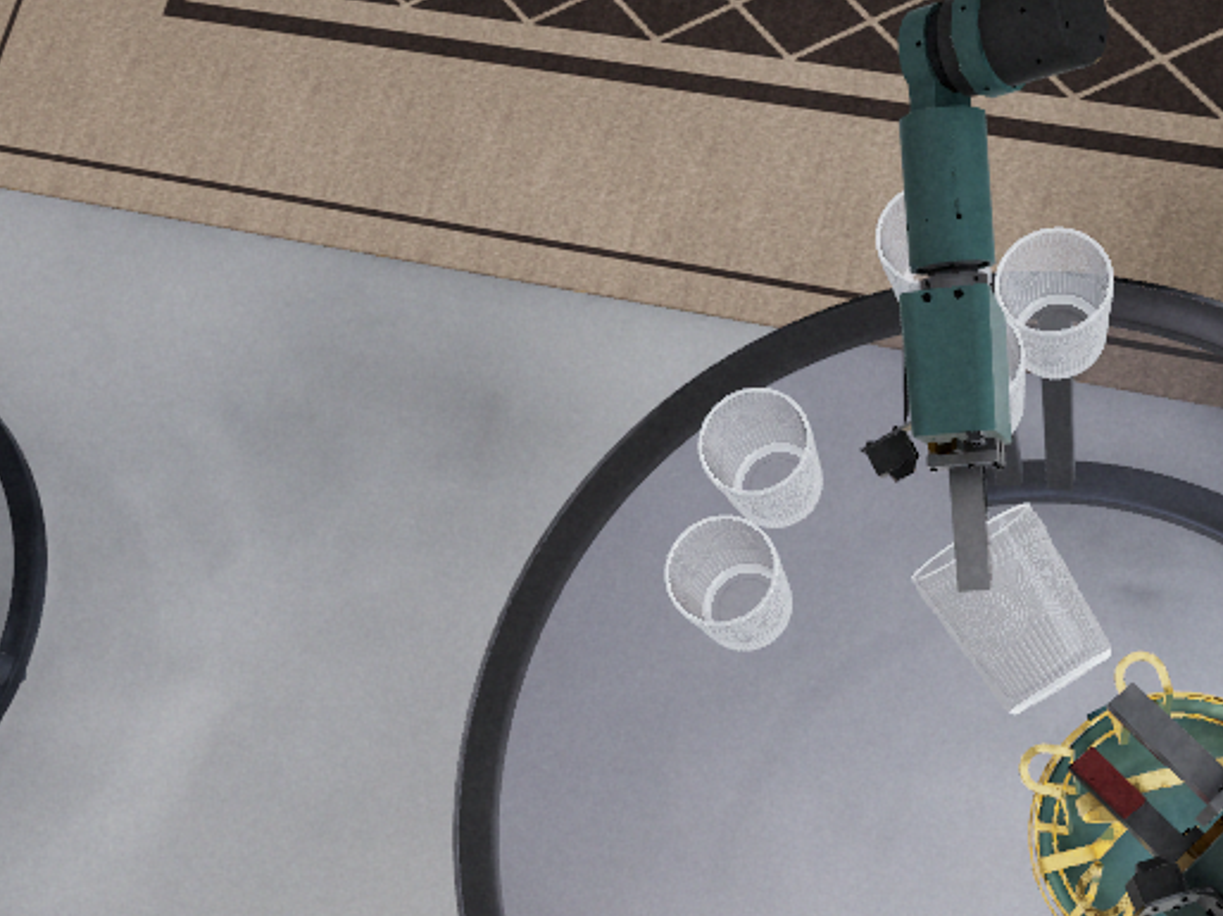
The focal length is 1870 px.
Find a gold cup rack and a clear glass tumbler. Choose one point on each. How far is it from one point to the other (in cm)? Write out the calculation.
Gold cup rack: at (1093, 874), depth ≈ 110.6 cm
Clear glass tumbler: at (712, 560), depth ≈ 134.2 cm
Gap in the image plane ≈ 29.9 cm
Depth gap = 134.2 - 110.6 = 23.6 cm
Distance = √(gap in the image plane² + depth gap²) = √(29.9² + 23.6²) = 38.1 cm
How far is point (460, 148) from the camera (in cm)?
202.2
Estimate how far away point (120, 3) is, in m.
2.172
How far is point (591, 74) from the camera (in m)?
2.006
